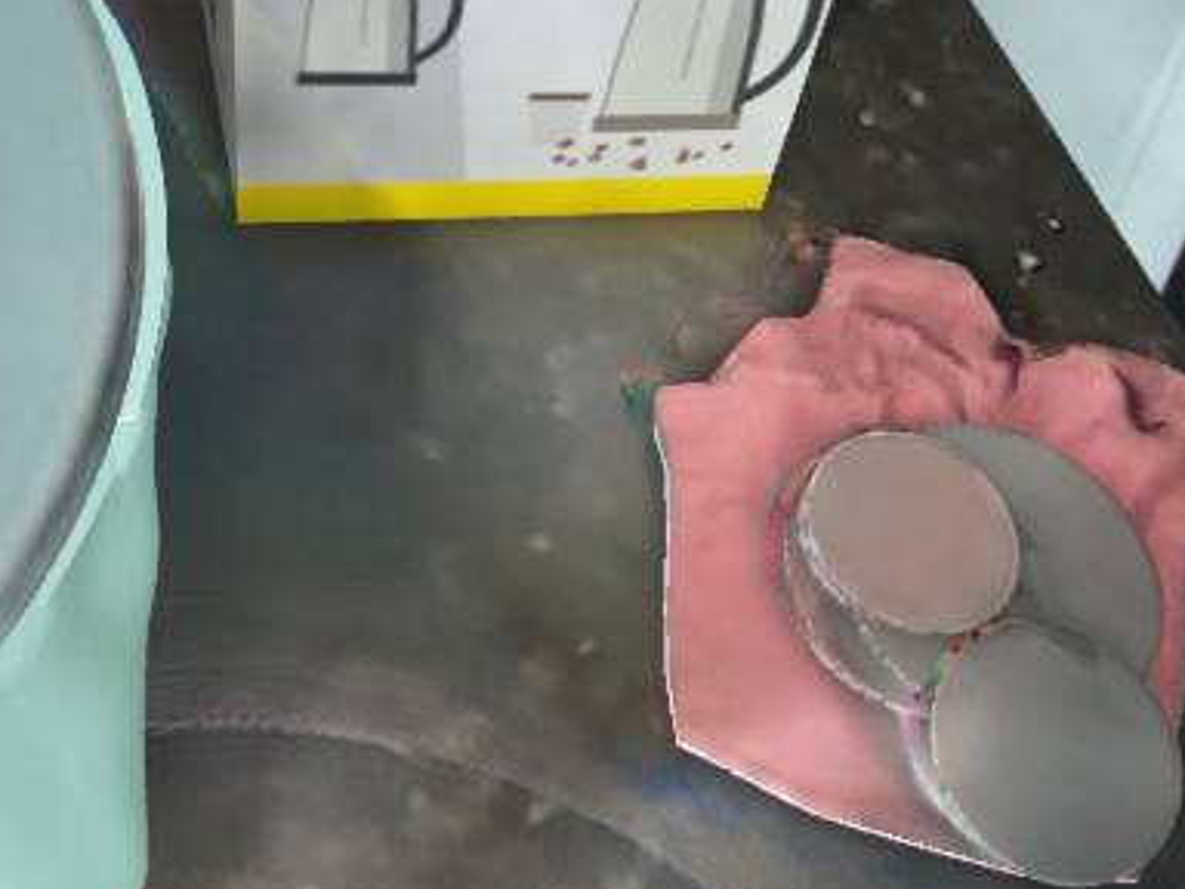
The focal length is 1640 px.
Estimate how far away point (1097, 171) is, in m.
1.009
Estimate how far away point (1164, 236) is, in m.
1.013
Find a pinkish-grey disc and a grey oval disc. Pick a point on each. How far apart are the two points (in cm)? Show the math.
Pinkish-grey disc: at (942, 566), depth ≈ 41.2 cm
Grey oval disc: at (1047, 770), depth ≈ 39.3 cm
Difference in the image plane ≈ 5.4 cm
Depth difference = 41.2 − 39.3 = 1.9 cm
Distance = √(difference in the image plane² + depth difference²) = √(5.4² + 1.9²) = 5.7 cm
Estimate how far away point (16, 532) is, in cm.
17.7
